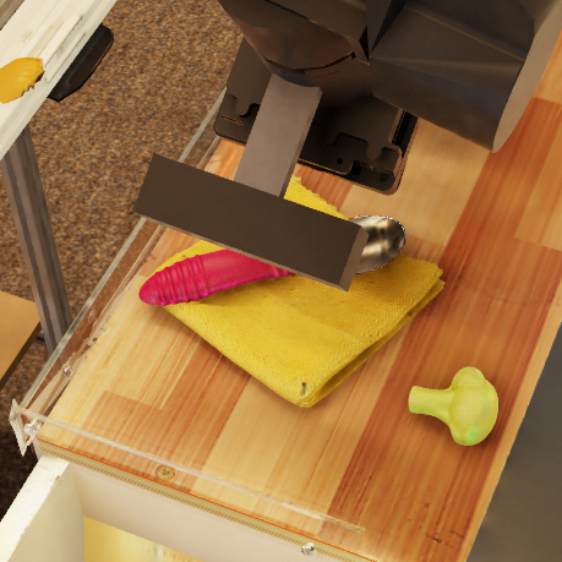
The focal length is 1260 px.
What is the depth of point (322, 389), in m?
0.58
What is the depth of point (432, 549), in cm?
53.4
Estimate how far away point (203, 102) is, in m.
1.45
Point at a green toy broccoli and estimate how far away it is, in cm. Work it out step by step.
Location: (468, 420)
Opposite edges: (443, 421), (478, 369)
Size in the image = √((478 - 443)² + (421 - 369)²) = 63 px
True size ≈ 2.8 cm
Distance = focal length · true size / size in the image = 1260 · 2.8 / 63 = 56.0 cm
